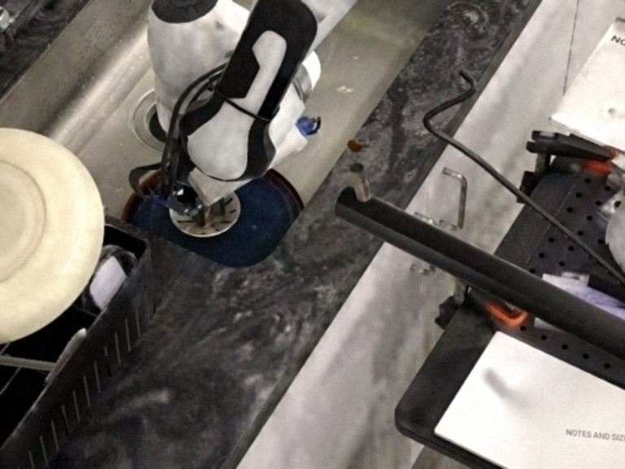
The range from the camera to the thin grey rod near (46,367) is 150 cm.
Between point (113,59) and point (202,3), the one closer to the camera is point (202,3).
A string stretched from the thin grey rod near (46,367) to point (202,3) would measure 40 cm.
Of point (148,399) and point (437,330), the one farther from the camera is point (437,330).
